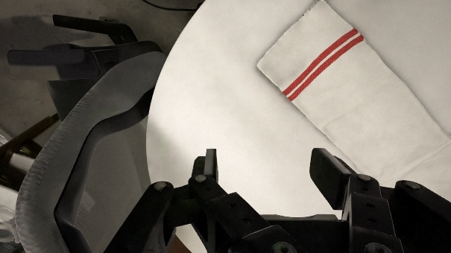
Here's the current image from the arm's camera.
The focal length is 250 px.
What distance separates the spot at pixel [368, 111] from the camera in centimetres? Round it. Say it as you would aloud.
=> forty-two centimetres
What up/down adjustment of the end effector, in its own frame, centers it on the spot at pixel [403, 162] in centimetres? Round it. Say it as you would aloud.
=> down: fourteen centimetres
what's the side-to-side gap from the fingers to the spot at pixel [368, 111]
Give it in centimetres. Round it. Say it as you would aloud.
=> right: twenty-three centimetres
What lateral offset separates the spot at pixel [403, 162] from the gripper's fingertips in centimetres? Round it. Say it as you would aloud.
=> right: thirty-two centimetres
